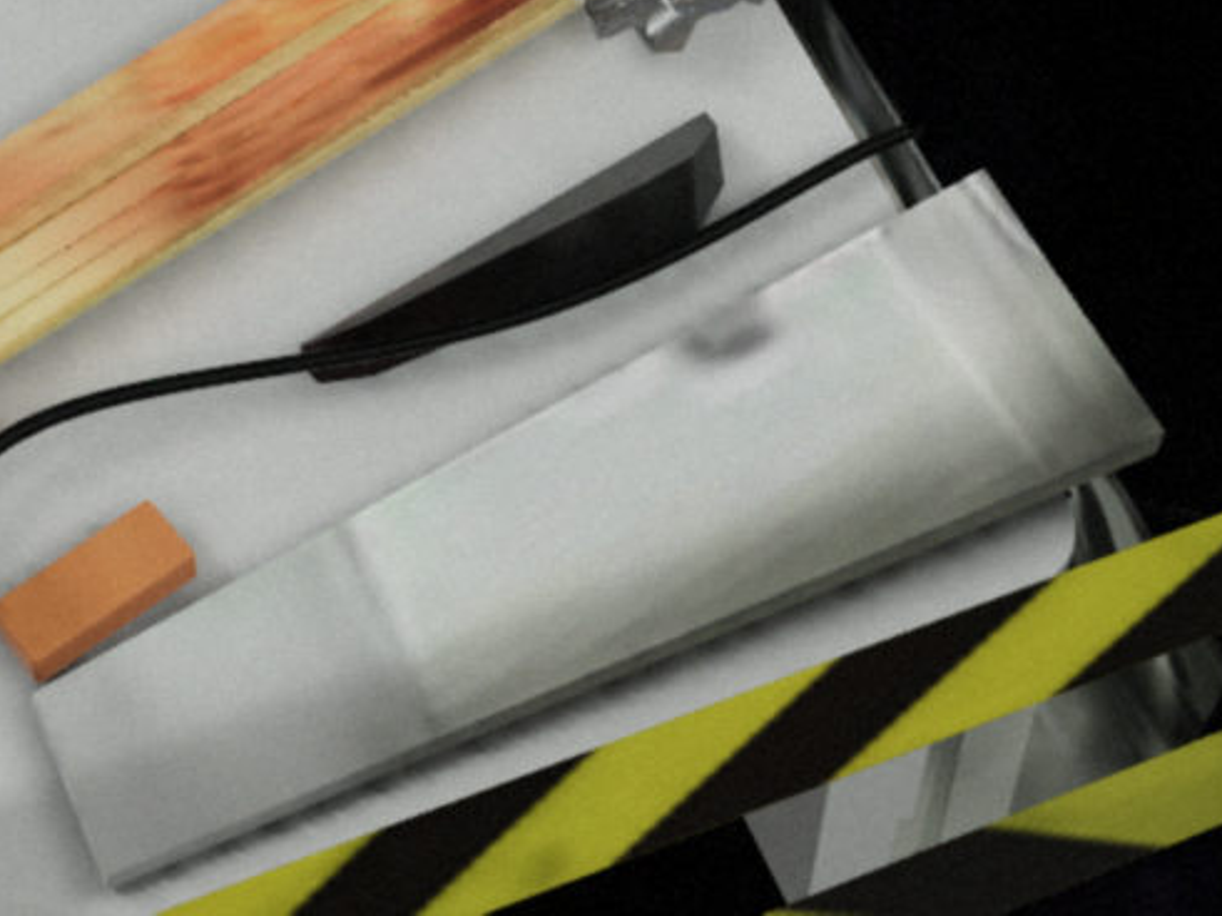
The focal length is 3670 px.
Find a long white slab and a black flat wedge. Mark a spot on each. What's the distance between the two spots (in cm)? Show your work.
Long white slab: at (411, 598), depth ≈ 96.1 cm
Black flat wedge: at (623, 245), depth ≈ 102.1 cm
Gap in the image plane ≈ 11.0 cm
Depth gap = 102.1 - 96.1 = 6.0 cm
Straight-line distance = √(gap in the image plane² + depth gap²) = √(11.0² + 6.0²) = 12.5 cm
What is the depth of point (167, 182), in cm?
102.9
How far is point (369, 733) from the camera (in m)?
0.940
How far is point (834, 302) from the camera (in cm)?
100.6
